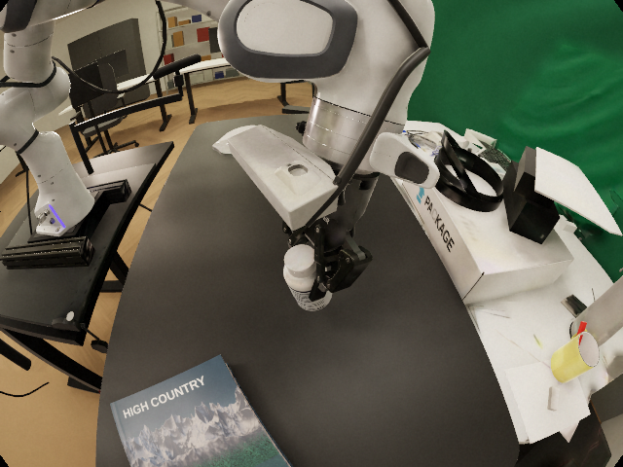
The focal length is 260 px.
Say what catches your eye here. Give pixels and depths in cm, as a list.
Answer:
- black box (525,224): 44.6 cm
- black round band (477,165): 61.9 cm
- yellow mug (571,368): 28.2 cm
- white flat panel (556,169): 42.8 cm
- white box (486,254): 43.0 cm

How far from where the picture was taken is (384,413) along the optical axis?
1.037ft

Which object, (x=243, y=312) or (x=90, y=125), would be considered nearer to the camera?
(x=243, y=312)

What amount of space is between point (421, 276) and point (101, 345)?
0.684 meters

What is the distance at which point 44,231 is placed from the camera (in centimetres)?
45.0

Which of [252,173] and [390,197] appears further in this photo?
[390,197]

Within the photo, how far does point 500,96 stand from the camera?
826mm

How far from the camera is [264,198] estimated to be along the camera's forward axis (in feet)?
2.198

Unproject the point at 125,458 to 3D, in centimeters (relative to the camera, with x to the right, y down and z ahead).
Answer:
(-28.8, 34.8, 22.4)

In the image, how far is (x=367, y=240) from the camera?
0.570 m

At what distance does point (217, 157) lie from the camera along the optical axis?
83.9 centimetres

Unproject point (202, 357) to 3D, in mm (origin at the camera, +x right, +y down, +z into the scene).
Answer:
(-178, 203, 373)

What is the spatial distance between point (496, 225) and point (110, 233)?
931 millimetres

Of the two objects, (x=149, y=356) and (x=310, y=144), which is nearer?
(x=310, y=144)

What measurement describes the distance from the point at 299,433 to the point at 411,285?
1.104 feet

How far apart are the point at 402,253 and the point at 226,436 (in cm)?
47.4

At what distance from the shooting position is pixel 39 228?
45.7cm

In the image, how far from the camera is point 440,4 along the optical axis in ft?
2.918
